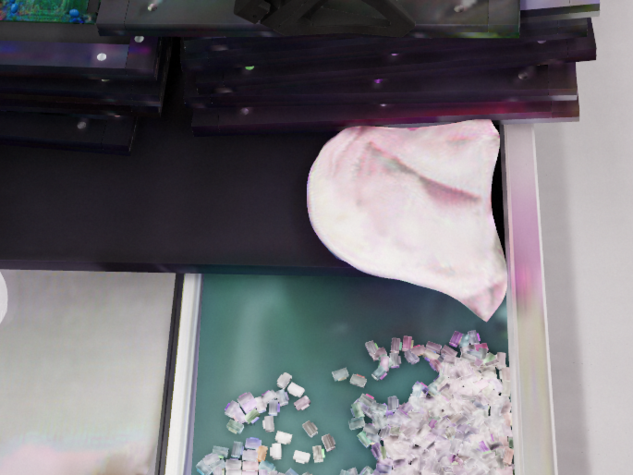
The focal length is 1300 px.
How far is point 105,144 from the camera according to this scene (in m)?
0.897

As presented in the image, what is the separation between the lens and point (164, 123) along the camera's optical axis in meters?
0.920

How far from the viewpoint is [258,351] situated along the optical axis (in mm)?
838

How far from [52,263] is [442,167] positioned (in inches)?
10.43

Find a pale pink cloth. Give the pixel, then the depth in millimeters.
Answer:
[400, 216], 827 millimeters

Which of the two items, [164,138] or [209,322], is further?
[164,138]

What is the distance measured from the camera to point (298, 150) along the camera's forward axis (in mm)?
905

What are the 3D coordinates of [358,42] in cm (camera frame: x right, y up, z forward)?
(2.7, 12.7, 84.8)

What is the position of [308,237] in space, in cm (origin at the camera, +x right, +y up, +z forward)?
(-0.6, 0.0, 86.7)

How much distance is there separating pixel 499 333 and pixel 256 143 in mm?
215

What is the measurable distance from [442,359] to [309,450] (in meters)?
0.103

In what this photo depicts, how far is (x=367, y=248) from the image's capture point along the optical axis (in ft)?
2.727

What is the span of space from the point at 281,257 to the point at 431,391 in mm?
133

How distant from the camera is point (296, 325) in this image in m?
0.848

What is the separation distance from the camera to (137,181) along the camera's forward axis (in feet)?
2.932

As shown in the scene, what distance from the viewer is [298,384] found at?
82.5cm

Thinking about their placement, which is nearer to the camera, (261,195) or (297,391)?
(297,391)

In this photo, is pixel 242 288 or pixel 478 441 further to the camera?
pixel 242 288
